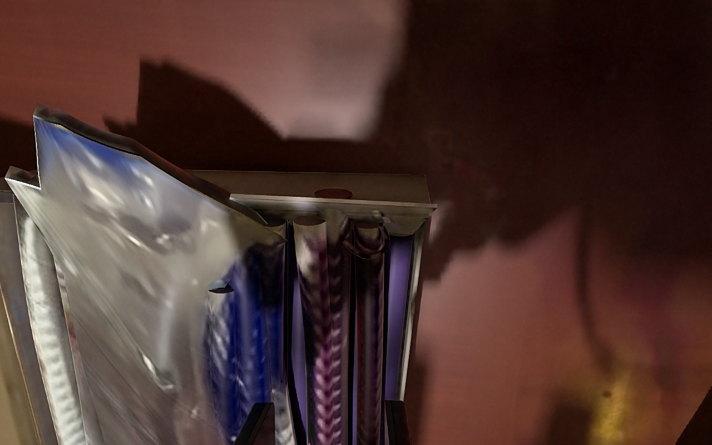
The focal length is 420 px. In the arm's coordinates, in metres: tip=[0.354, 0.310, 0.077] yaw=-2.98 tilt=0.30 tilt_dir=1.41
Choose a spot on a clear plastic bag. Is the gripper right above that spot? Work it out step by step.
Clear plastic bag: at (109, 223)
Going straight down, the gripper lands at: (345, 357)
Gap right in the image ≈ -0.089 m
Gap up in the image ≈ 0.068 m
Image right, in the arm's axes = (cos(yaw), sin(yaw)) = (cos(-2.98), sin(-2.98)) = (-0.987, -0.161)
Image up, in the arm's axes = (-sin(yaw), cos(yaw)) = (0.161, -0.987)
Move = gap right × image right + gap up × image up = -0.089 × (-0.987, -0.161) + 0.068 × (0.161, -0.987) = (0.099, -0.053) m
Target = tip + move = (0.354, 0.310) + (0.099, -0.053) = (0.453, 0.257) m
Distance to move = √(0.099² + (-0.053)²) = 0.112 m
Lined up (within 0.02 m)? 0.112 ≥ 0.02, so no
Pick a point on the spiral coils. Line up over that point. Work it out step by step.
Spiral coils: at (331, 294)
Going straight down, the gripper lands at: (345, 357)
Gap right in the image ≈ -0.004 m
Gap up in the image ≈ 0.035 m
Image right, in the arm's axes = (cos(yaw), sin(yaw)) = (cos(-2.98), sin(-2.98)) = (-0.987, -0.161)
Image up, in the arm's axes = (-sin(yaw), cos(yaw)) = (0.161, -0.987)
Move = gap right × image right + gap up × image up = -0.004 × (-0.987, -0.161) + 0.035 × (0.161, -0.987) = (0.010, -0.034) m
Target = tip + move = (0.354, 0.310) + (0.010, -0.034) = (0.364, 0.276) m
Distance to move = √(0.010² + (-0.034)²) = 0.035 m
Lined up to begin with (within 0.02 m)? 0.035 ≥ 0.02, so no
